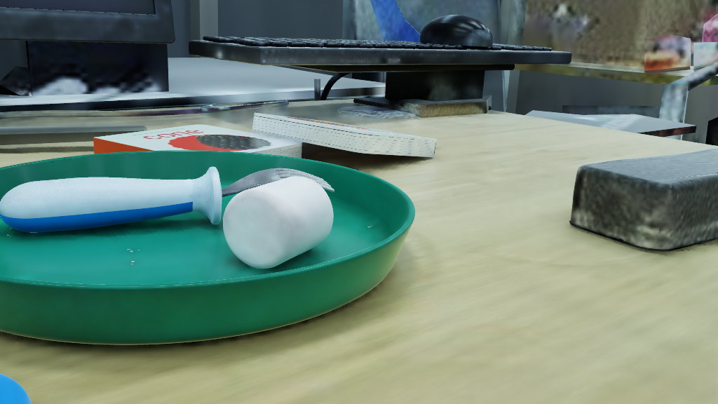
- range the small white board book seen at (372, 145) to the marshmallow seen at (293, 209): 18.8 centimetres.
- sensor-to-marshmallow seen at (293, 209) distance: 22.8 centimetres.
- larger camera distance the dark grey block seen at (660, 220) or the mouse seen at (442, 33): The mouse.
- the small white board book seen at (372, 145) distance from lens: 40.9 centimetres.
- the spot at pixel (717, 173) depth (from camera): 30.6 centimetres.
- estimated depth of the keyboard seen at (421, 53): 64.2 centimetres.
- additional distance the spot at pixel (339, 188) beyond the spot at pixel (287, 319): 12.5 centimetres.
